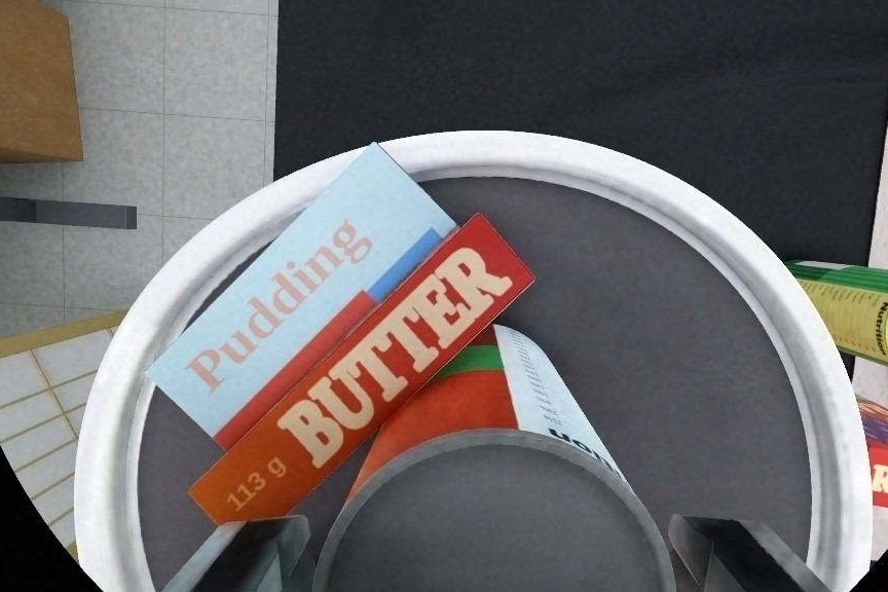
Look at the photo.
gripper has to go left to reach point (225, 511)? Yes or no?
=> yes
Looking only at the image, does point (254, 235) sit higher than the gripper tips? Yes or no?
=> yes
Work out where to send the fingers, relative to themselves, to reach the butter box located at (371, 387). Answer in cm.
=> 2.9 cm to the left, 2.9 cm up and 1.4 cm forward
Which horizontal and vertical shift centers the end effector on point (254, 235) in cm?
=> 8.8 cm to the left and 6.5 cm up
